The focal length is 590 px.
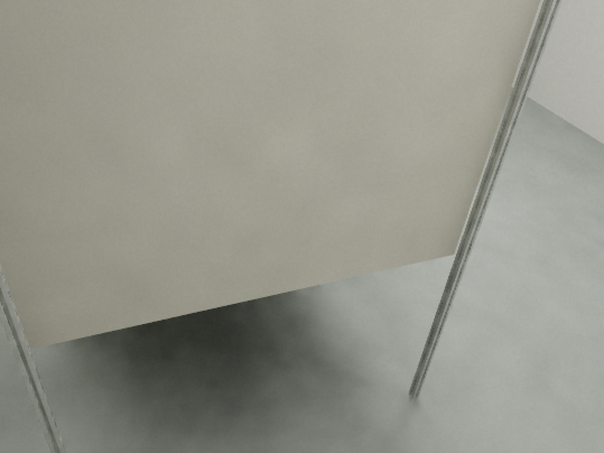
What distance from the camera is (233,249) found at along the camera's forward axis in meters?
1.453

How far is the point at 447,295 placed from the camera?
190.7 cm

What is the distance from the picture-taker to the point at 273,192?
4.588ft

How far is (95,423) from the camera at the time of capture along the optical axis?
201.8 centimetres

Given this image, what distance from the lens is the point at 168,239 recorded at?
4.447ft

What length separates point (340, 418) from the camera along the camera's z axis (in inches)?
83.70

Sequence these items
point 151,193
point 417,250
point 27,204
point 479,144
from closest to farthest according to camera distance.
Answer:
point 27,204
point 151,193
point 479,144
point 417,250

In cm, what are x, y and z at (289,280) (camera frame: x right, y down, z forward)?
(-3.3, 14.8, 160.3)

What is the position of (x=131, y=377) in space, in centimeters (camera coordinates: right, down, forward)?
(-62.2, 55.2, 218.1)

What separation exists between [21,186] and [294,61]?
58.5cm

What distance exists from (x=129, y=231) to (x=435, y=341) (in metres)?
1.201

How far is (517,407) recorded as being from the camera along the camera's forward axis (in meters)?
2.245

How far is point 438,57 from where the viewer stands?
135.4 centimetres

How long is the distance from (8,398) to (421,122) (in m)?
1.670

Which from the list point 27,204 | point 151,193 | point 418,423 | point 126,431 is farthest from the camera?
point 418,423

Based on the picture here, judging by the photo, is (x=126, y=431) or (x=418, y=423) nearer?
(x=126, y=431)

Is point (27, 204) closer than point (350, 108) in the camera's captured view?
Yes

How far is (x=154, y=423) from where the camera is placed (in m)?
2.039

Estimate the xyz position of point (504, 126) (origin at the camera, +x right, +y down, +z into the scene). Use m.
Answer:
(0.547, -0.270, 1.553)

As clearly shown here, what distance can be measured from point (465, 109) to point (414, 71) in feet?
0.718

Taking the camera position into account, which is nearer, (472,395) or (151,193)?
(151,193)

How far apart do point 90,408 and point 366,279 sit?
4.270 ft

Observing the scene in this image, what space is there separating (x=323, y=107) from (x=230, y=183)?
0.270m
